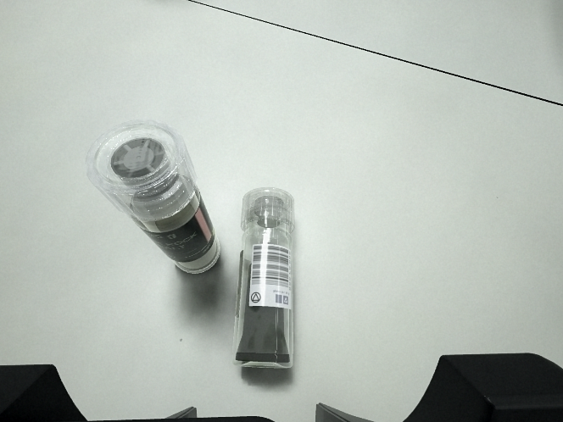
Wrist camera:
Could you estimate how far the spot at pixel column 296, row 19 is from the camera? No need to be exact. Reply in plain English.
The spot at pixel column 296, row 19 lies at roughly 44 cm from the camera.
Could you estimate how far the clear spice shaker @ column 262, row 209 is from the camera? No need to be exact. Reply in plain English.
The clear spice shaker @ column 262, row 209 lies at roughly 21 cm from the camera.
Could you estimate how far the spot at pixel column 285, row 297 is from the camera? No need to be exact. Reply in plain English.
The spot at pixel column 285, row 297 lies at roughly 19 cm from the camera.
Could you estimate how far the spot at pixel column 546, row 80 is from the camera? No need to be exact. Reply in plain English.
The spot at pixel column 546, row 80 lies at roughly 39 cm from the camera.
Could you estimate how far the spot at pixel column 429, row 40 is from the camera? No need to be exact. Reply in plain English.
The spot at pixel column 429, row 40 lies at roughly 43 cm from the camera.
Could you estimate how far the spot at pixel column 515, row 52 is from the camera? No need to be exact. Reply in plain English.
The spot at pixel column 515, row 52 lies at roughly 42 cm from the camera.
